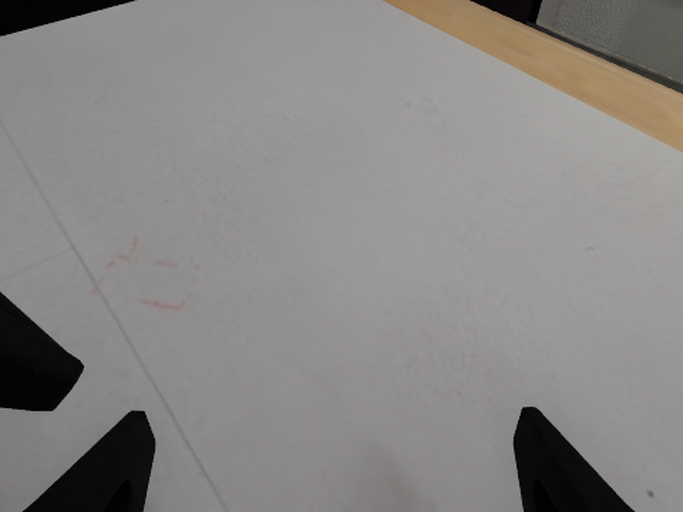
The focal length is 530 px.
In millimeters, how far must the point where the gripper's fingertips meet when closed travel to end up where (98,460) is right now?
51

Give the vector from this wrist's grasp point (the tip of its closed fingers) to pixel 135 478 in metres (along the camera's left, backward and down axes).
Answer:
(0.044, 0.006, 0.010)

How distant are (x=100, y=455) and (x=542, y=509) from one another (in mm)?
93

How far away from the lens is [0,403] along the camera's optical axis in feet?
0.239

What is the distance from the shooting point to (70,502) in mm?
95

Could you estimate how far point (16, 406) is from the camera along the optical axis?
7.4 cm

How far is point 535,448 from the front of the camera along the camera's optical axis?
112 mm

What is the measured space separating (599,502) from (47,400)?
8.9cm

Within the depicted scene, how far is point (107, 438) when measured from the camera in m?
0.113

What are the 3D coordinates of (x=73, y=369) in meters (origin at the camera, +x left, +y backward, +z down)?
(0.034, -0.068, 0.014)

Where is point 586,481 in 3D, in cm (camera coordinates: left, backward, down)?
(-4.5, -9.5, 4.1)

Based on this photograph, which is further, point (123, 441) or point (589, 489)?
point (123, 441)

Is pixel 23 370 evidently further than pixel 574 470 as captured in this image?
No

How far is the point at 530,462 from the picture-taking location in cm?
11.5

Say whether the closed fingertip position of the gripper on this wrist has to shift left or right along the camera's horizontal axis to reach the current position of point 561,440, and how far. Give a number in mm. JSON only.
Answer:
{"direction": "right", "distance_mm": 47}

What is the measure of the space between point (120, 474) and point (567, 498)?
0.090m

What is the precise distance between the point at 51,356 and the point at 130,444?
0.198ft

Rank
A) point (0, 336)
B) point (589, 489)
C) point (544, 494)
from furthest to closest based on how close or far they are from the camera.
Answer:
1. point (544, 494)
2. point (589, 489)
3. point (0, 336)

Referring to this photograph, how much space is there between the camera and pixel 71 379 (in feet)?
0.223

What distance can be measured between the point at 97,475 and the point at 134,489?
19 mm

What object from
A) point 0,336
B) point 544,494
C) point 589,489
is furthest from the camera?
point 544,494

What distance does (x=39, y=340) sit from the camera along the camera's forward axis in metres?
0.065

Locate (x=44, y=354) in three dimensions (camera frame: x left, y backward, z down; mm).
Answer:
(36, -65, 12)

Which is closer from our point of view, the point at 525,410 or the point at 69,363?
the point at 69,363

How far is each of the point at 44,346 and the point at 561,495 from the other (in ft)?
0.301

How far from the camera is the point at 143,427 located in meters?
0.125
